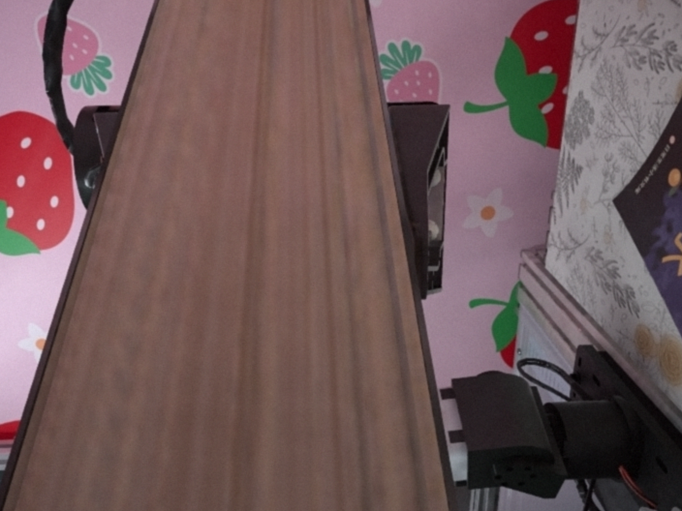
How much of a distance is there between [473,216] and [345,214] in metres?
0.775

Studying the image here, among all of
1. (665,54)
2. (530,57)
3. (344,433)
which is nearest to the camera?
(344,433)

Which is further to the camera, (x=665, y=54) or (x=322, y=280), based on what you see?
(x=665, y=54)

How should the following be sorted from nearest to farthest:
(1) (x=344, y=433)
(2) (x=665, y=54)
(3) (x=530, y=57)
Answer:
(1) (x=344, y=433)
(2) (x=665, y=54)
(3) (x=530, y=57)

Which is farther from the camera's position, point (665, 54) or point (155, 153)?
point (665, 54)

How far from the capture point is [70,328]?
0.024 metres

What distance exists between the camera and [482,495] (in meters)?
1.080

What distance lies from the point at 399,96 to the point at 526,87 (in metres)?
0.147

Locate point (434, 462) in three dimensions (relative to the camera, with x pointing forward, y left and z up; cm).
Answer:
(2.1, -0.3, -0.7)

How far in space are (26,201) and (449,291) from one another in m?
0.542

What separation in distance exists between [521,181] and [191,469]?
2.593ft

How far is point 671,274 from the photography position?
17.65 inches

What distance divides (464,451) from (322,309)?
19.18 inches

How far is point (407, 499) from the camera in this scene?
2.0cm

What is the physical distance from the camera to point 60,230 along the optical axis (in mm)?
756

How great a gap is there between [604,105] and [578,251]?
148 millimetres

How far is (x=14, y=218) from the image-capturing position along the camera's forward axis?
74.6 cm

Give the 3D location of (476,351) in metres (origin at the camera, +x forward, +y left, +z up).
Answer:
(0.864, -0.184, -0.132)

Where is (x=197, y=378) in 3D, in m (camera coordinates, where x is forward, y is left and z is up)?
(0.023, 0.005, -0.005)

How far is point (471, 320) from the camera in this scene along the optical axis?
0.844 metres

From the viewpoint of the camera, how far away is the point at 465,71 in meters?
0.716

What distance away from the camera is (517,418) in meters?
0.487

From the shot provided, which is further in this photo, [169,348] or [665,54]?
[665,54]
